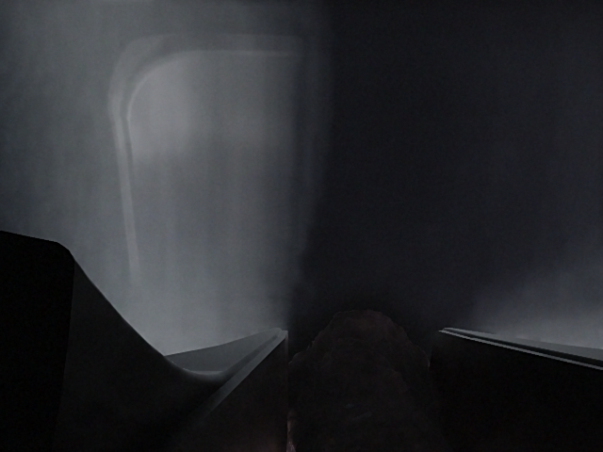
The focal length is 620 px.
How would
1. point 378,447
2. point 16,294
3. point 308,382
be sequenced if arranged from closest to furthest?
point 16,294, point 378,447, point 308,382

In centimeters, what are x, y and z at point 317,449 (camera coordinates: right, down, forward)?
(0.2, 3.1, 8.5)

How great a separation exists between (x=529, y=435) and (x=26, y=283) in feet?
0.20

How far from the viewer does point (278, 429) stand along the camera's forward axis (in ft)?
0.26

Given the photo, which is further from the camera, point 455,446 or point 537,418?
point 455,446

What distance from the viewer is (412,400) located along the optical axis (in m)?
0.09

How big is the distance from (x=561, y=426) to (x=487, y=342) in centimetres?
2.1

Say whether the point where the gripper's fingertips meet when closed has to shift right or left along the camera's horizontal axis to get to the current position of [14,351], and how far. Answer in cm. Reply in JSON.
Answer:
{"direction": "left", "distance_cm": 2.2}

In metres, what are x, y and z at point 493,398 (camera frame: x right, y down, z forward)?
(0.023, 0.021, 0.075)

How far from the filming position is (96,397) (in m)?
0.02

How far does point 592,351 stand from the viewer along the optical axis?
60 millimetres

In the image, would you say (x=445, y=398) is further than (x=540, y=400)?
Yes

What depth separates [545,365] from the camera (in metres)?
0.06

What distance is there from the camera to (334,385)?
9.0 centimetres

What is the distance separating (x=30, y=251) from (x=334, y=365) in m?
0.08

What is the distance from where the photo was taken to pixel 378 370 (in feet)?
0.30

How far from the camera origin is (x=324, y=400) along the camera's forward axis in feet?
0.30

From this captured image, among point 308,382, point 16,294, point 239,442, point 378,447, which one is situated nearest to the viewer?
point 16,294

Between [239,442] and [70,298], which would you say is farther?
[239,442]

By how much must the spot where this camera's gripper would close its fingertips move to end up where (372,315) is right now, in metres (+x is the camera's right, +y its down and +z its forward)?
(0.003, -0.006, -0.001)

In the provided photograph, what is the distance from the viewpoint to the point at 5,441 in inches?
1.49

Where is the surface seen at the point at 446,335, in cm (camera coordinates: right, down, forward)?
(2.3, 1.7, 9.7)

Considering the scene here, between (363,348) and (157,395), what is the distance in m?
0.07

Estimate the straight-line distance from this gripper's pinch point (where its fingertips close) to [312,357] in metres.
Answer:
0.007

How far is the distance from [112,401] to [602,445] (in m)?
0.04

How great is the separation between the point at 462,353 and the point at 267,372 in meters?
0.04
